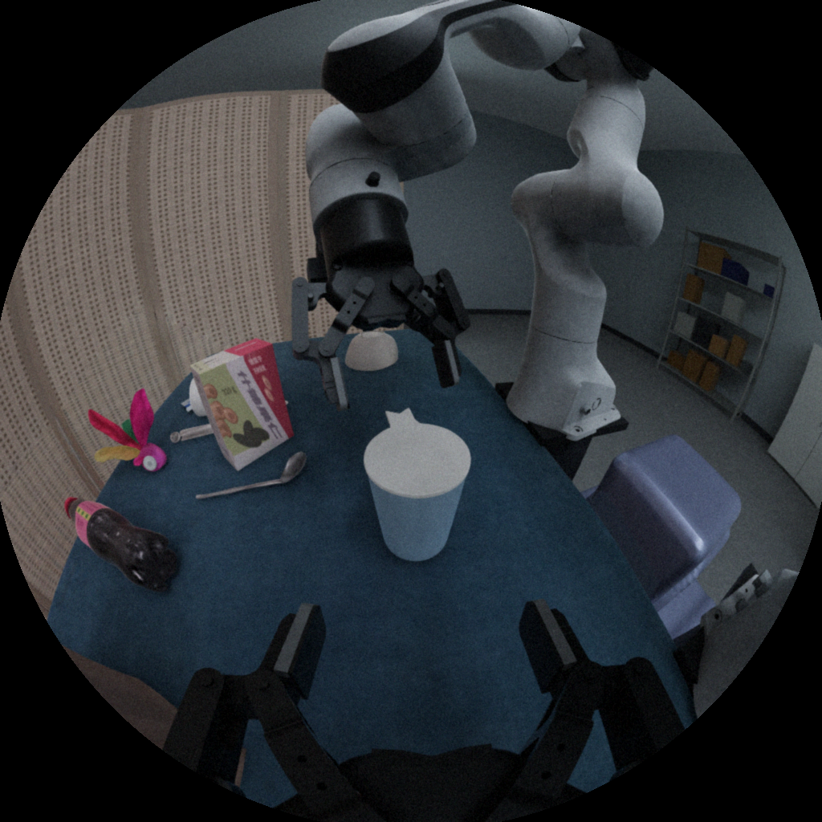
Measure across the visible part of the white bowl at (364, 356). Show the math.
Actual size ≈ 10.8 cm
Edge pixels: (347, 350), (397, 350)
Size in the image = 397 - 347 = 50 px
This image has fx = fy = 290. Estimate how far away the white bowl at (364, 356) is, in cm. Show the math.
Depth = focal length * actual size / size in the image = 290 * 10.8 / 50 = 62.6 cm
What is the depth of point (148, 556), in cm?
16.7
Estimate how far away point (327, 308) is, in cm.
110.8
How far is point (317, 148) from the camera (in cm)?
18.4
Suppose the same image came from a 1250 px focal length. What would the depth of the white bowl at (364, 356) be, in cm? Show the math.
Depth = focal length * actual size / size in the image = 1250 * 10.8 / 50 = 270.0 cm
